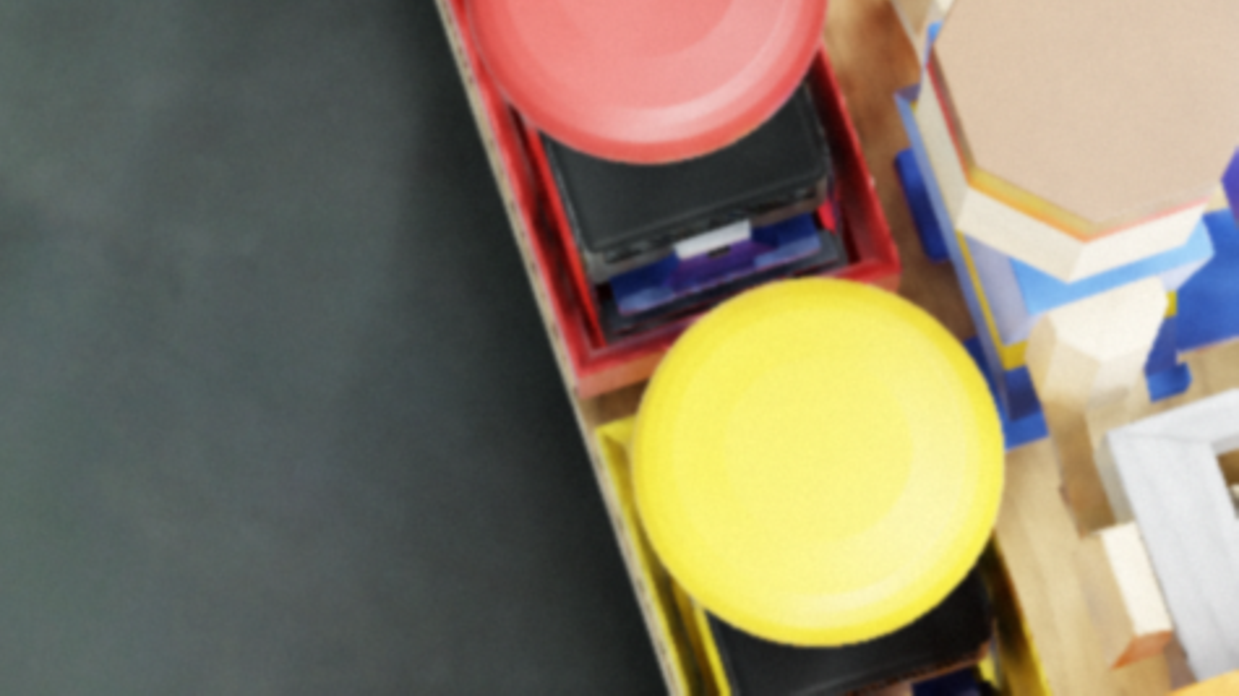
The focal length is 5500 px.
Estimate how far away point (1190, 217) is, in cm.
53.4
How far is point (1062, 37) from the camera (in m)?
0.52
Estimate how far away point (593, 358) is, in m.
0.64
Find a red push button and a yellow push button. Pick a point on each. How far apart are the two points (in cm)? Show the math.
Red push button: at (650, 53), depth ~ 59.2 cm
Yellow push button: at (856, 527), depth ~ 58.2 cm
Offset in the image plane ~ 5.5 cm
Depth offset = 59.2 - 58.2 = 1.0 cm
Straight-line distance = sqrt(offset in the image plane**2 + depth offset**2) = sqrt(5.5**2 + 1.0**2) = 5.6 cm
